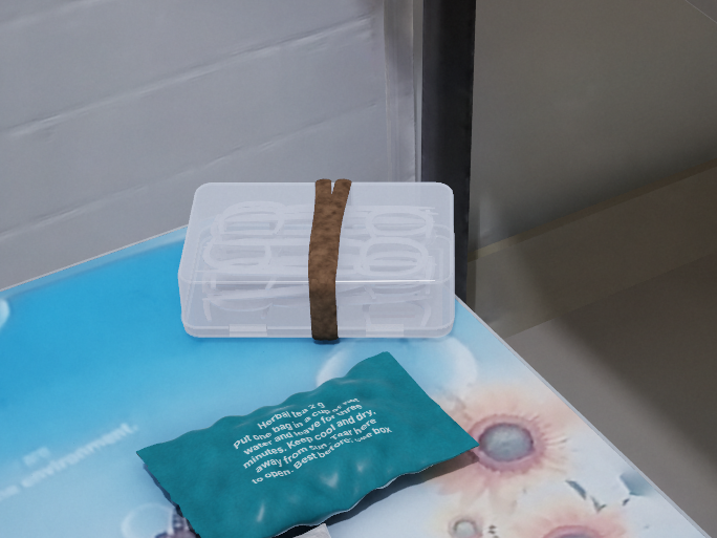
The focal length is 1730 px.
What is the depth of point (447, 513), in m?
0.484
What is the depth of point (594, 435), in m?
0.509
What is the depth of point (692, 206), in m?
1.424
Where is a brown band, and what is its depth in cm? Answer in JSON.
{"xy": [326, 205], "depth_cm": 56.0}
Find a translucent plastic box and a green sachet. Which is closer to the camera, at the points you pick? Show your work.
Translucent plastic box: pixel (252, 241), depth ≈ 54.7 cm
Green sachet: pixel (261, 493), depth ≈ 46.9 cm
Compare the depths: 46.9 < 54.7
Closer to the camera: green sachet
